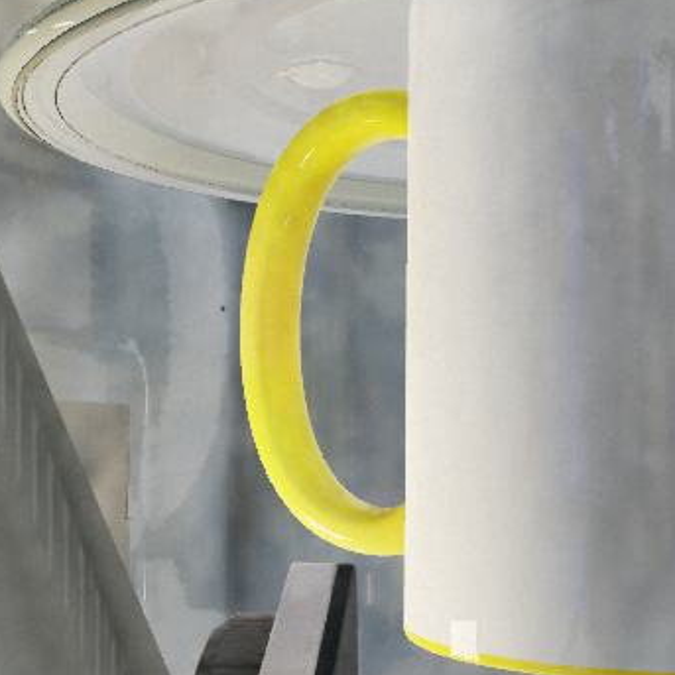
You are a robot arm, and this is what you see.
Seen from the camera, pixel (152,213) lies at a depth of 39.3 centimetres.
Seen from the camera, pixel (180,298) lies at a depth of 41.3 centimetres.
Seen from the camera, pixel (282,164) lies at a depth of 25.4 centimetres.
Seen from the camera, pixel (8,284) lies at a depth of 31.2 centimetres.
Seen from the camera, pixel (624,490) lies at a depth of 18.4 centimetres.
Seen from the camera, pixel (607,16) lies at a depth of 18.7 centimetres.
